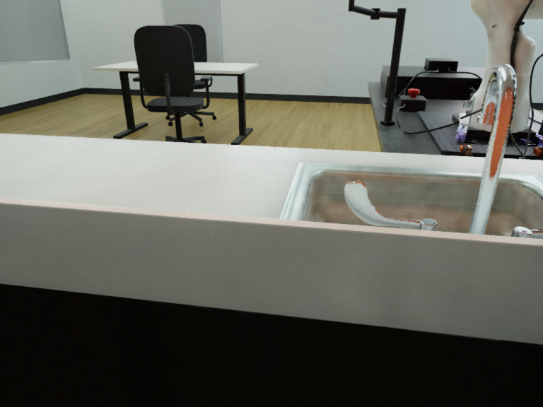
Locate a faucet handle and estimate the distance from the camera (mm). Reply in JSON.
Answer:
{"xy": [361, 205], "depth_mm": 488}

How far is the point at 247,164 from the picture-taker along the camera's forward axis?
0.873 m

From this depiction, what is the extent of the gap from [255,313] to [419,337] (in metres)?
0.169

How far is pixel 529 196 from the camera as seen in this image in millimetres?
764

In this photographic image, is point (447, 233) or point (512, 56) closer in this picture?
point (447, 233)

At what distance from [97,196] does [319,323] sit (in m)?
0.480

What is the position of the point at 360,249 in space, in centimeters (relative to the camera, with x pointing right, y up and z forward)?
(8.4, -4.4, 38.2)

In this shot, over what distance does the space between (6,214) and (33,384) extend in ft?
0.851

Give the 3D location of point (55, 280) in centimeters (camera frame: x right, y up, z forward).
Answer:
(-24.7, -8.8, 46.3)

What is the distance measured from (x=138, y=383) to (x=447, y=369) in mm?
365

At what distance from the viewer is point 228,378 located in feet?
1.570

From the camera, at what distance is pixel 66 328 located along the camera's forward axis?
0.492 m

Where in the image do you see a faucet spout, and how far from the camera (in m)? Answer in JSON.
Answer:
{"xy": [500, 119], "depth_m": 0.404}

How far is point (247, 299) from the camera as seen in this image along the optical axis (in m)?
0.428

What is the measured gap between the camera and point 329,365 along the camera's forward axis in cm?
44.4

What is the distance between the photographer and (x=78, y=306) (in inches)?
18.62

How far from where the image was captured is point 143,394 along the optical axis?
0.517 meters

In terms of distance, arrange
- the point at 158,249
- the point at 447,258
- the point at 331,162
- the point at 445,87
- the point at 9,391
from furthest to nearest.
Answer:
the point at 445,87 > the point at 331,162 > the point at 9,391 > the point at 158,249 > the point at 447,258

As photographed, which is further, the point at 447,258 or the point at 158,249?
the point at 158,249
